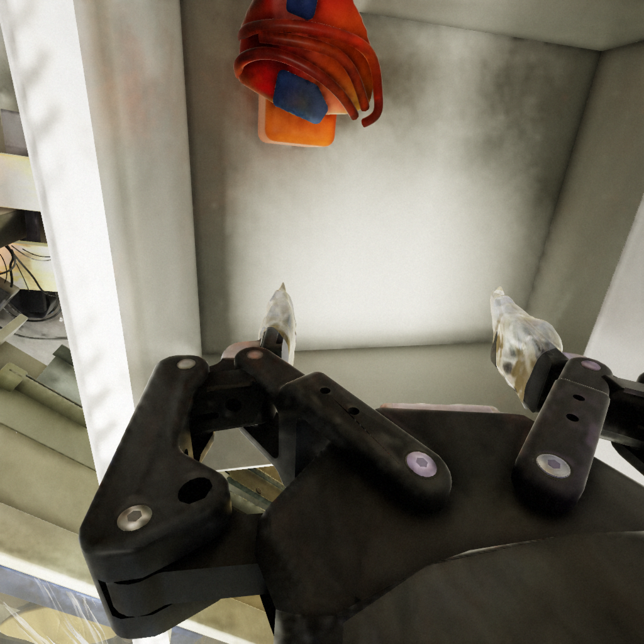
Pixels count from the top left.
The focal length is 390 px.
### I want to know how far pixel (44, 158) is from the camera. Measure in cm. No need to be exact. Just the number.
11

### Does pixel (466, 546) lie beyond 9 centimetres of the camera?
no

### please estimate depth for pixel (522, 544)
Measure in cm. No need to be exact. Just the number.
4

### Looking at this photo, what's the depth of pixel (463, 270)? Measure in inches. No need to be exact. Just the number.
19

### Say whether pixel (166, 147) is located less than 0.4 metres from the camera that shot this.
yes

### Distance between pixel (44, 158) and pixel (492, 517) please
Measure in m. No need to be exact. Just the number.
0.14

